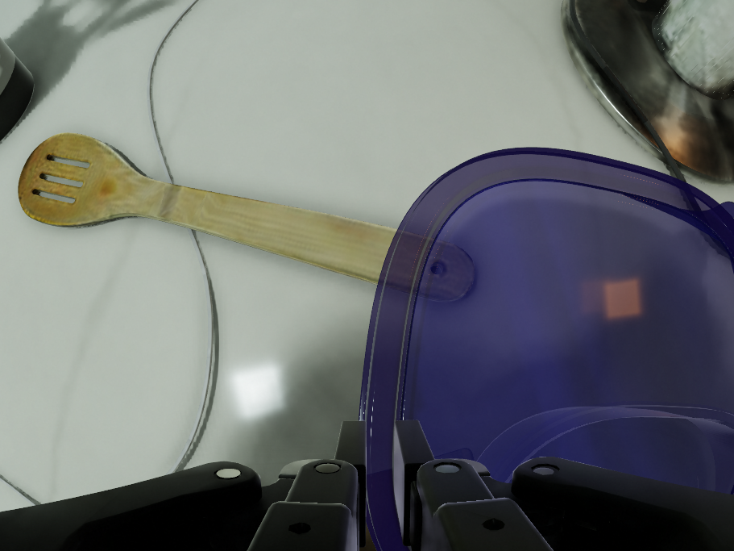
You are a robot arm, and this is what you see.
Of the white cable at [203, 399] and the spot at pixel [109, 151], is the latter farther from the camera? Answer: Yes
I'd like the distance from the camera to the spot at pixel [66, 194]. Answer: 22 cm
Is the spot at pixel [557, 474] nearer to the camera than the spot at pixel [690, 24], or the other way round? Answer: The spot at pixel [557, 474]
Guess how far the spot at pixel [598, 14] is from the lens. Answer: 23 cm
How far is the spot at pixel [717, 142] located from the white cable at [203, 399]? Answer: 35 cm
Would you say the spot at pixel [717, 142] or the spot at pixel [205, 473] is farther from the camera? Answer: The spot at pixel [717, 142]
